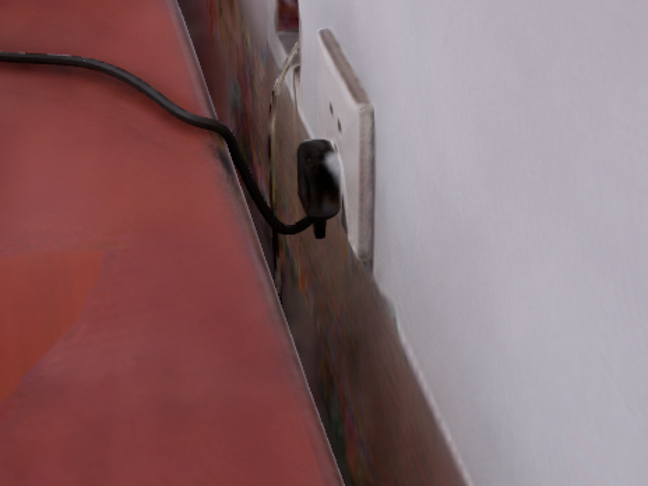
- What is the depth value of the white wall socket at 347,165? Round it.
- 0.54 m
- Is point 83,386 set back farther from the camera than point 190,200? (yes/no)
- no
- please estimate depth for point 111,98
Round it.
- 0.54 m
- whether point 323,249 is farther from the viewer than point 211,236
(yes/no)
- yes
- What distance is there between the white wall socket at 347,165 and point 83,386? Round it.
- 0.20 m
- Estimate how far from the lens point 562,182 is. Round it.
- 0.31 m
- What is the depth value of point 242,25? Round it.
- 0.87 m
